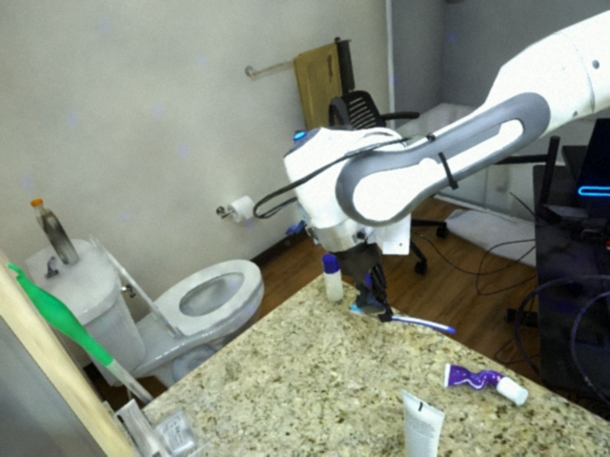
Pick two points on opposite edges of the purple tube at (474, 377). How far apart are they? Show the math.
Actual size ≈ 9.0 cm
Edges: (445, 374), (499, 381)
Apparent size = √((499 − 445)² + (381 − 374)²) = 54 px
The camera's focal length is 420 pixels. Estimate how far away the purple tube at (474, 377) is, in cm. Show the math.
Depth = focal length × actual size ÷ apparent size = 420 × 9.0 ÷ 54 = 70.0 cm
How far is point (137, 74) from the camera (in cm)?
166.6
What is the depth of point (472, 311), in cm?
196.8
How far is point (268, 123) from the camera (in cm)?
219.1
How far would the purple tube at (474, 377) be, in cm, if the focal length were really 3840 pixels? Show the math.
Depth = focal length × actual size ÷ apparent size = 3840 × 9.0 ÷ 54 = 640.0 cm
